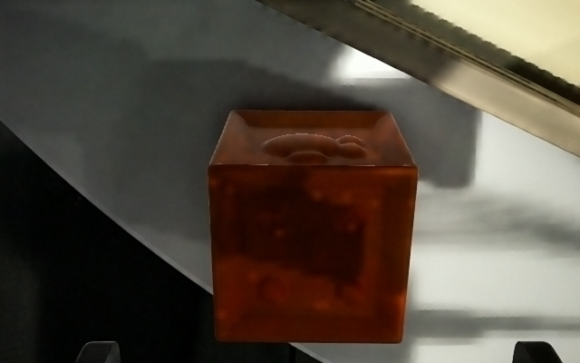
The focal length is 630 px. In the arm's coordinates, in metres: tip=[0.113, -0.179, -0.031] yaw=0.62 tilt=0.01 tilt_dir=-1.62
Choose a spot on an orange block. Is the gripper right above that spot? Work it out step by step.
Orange block: at (335, 259)
Where the gripper would land: (311, 284)
Gap right in the image ≈ 0.007 m
Gap up in the image ≈ 0.008 m
Image right, in the arm's axes = (cos(yaw), sin(yaw)) = (cos(0.62), sin(0.62)) = (0.814, 0.581)
Image up, in the arm's axes = (-sin(yaw), cos(yaw)) = (-0.581, 0.814)
Move = gap right × image right + gap up × image up = 0.007 × (0.814, 0.581) + 0.008 × (-0.581, 0.814) = (0.001, 0.011) m
Target = tip + move = (0.113, -0.179) + (0.001, 0.011) = (0.114, -0.168) m
Distance to move = √(0.001² + 0.011²) = 0.011 m
Lined up (within 0.02 m)? 0.011 < 0.02, so yes
